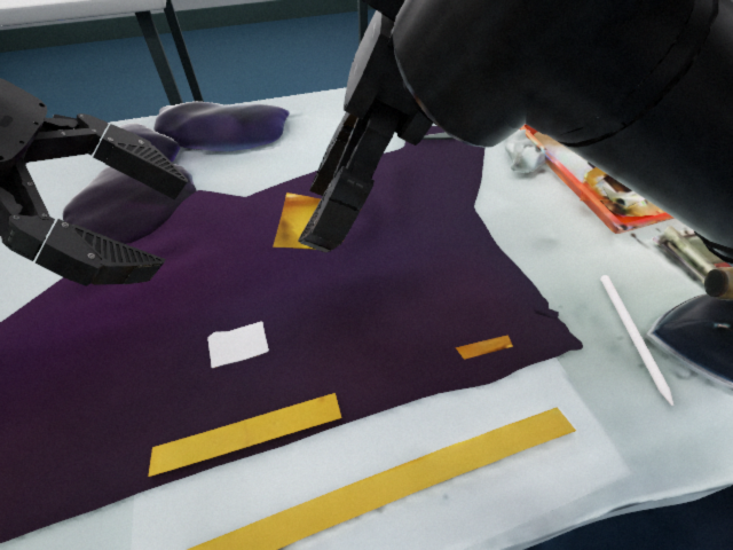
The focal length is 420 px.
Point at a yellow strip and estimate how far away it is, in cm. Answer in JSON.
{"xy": [199, 446], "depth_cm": 37.0}
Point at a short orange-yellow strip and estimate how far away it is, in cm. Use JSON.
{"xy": [493, 345], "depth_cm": 43.3}
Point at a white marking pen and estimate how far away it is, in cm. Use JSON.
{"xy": [619, 306], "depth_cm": 45.8}
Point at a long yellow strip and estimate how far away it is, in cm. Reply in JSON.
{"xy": [523, 438], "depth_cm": 37.0}
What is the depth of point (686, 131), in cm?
16.3
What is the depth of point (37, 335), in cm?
45.0
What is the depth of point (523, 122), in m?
0.183
